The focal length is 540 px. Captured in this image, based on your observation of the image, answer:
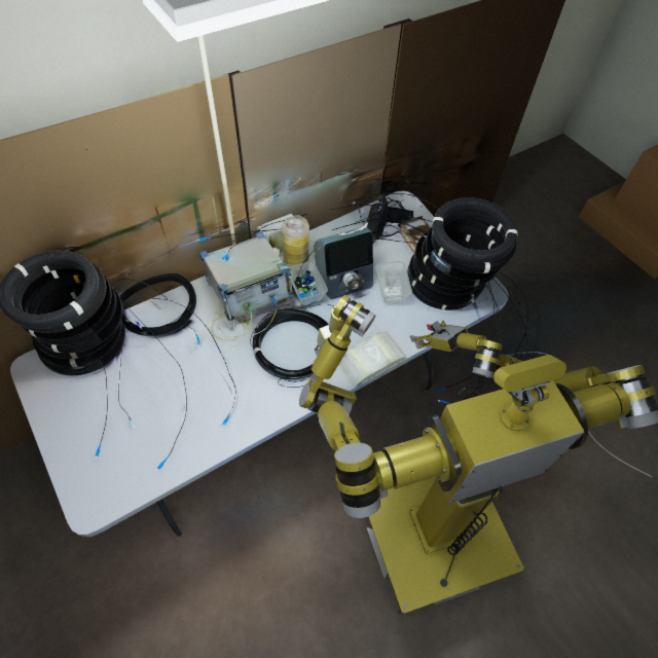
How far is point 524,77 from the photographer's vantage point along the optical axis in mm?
2579

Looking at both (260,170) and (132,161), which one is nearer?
(132,161)

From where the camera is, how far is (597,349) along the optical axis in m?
2.98

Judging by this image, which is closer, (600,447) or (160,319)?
(160,319)

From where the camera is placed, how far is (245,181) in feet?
6.93

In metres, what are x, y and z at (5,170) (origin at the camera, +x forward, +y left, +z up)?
(1.606, 0.954, 0.468)

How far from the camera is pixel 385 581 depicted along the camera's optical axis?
2288mm

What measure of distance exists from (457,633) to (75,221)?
6.984ft

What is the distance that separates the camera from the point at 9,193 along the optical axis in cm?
166.5

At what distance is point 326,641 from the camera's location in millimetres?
2158

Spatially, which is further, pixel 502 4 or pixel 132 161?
pixel 502 4

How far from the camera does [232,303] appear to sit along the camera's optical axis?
203.5 cm

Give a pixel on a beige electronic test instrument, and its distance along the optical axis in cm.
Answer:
(255, 275), 202.3 cm

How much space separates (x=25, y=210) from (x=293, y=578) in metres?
1.73

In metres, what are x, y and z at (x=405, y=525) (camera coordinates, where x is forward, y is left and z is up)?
(2.140, -0.301, -0.774)

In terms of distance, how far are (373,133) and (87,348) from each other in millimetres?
1421

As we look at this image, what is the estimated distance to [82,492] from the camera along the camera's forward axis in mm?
1741

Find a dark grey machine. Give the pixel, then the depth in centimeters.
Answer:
(348,254), 209.4 centimeters

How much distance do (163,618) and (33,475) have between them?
0.91 metres
